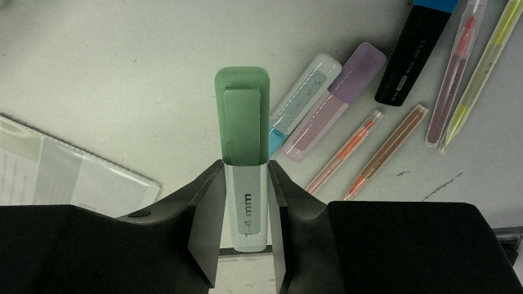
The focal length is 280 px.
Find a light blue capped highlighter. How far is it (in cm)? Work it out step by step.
Position in the image: (291, 116)
Edges: (278, 129), (332, 58)
Span in the image = √((332 − 278)² + (129 − 58)²) = 89 px
True span ≈ 7.3 cm
Depth = focal length × true span / span in the image = 280 × 7.3 / 89 = 23.0 cm
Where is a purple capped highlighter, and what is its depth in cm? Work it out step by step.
Position in the image: (317, 130)
Edges: (288, 159), (337, 98)
Span in the image = √((337 − 288)² + (159 − 98)²) = 78 px
True span ≈ 7.0 cm
Depth = focal length × true span / span in the image = 280 × 7.0 / 78 = 25.1 cm
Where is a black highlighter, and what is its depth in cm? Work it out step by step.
Position in the image: (402, 59)
Edges: (394, 47), (425, 63)
Span in the image = √((425 − 394)² + (63 − 47)²) = 35 px
True span ≈ 2.6 cm
Depth = focal length × true span / span in the image = 280 × 2.6 / 35 = 20.8 cm
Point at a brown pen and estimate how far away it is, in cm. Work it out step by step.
Position in the image: (382, 158)
Edges: (364, 177), (424, 107)
Span in the image = √((424 − 364)² + (177 − 107)²) = 92 px
True span ≈ 8.2 cm
Depth = focal length × true span / span in the image = 280 × 8.2 / 92 = 25.0 cm
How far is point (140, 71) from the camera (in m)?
0.237
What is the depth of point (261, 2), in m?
0.206
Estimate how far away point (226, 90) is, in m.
0.107
